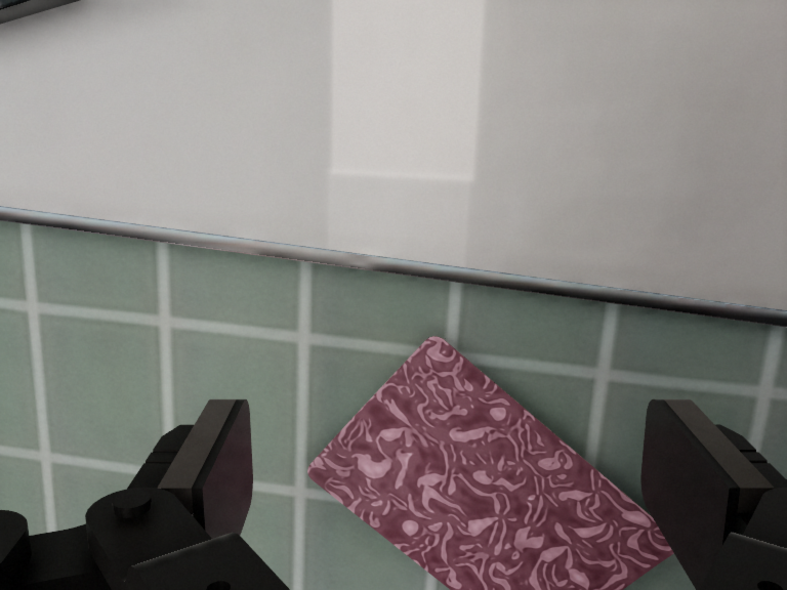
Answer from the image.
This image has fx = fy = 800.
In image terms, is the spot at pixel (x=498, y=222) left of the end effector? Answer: No.
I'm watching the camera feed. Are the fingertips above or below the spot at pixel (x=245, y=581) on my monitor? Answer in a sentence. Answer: The fingertips appear above the spot at pixel (x=245, y=581) in the frame.
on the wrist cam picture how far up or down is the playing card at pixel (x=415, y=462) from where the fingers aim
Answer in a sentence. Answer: Move 30 mm down.
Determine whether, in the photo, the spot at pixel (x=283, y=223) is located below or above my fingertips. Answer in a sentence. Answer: In the photo, the spot at pixel (x=283, y=223) is above the fingertips.
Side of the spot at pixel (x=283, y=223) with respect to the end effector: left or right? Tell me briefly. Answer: Easy: left.
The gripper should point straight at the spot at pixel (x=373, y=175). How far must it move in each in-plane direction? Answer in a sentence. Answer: It needs 15 mm left and 47 mm up.
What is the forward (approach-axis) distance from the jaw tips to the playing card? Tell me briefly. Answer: 50 mm in the pointing direction.
